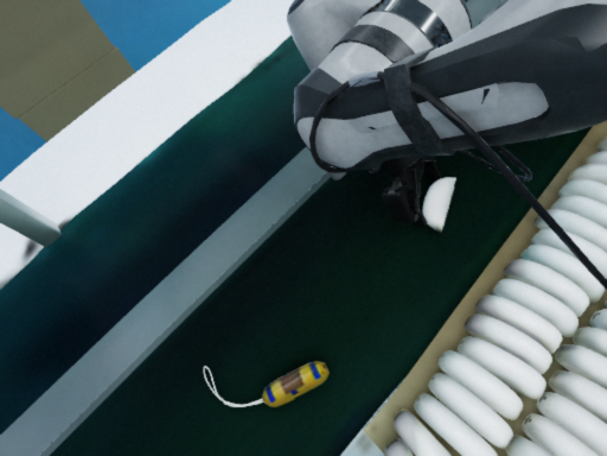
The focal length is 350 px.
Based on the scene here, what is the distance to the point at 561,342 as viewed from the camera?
420 millimetres

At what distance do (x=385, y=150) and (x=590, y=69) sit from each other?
135 millimetres

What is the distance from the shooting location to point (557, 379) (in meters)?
0.39

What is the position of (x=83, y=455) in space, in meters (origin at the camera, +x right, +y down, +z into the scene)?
(-0.319, 0.330, 0.511)

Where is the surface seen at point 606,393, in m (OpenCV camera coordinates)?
(0.308, 0.168, 0.358)

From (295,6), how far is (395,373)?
0.44 meters

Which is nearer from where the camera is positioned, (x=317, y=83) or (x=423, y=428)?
(x=317, y=83)

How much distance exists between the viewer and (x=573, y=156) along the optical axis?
0.54 m

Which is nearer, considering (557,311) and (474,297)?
(557,311)

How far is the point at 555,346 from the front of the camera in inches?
15.82

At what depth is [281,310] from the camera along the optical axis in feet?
1.80

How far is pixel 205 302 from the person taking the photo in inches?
23.19

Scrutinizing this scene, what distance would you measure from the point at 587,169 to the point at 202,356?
621mm

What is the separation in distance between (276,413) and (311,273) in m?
0.21

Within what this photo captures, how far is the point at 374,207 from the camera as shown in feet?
1.98

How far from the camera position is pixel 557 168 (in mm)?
556

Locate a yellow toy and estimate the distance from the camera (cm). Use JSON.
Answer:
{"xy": [294, 388], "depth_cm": 45.7}

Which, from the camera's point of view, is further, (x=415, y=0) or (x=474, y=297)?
(x=474, y=297)
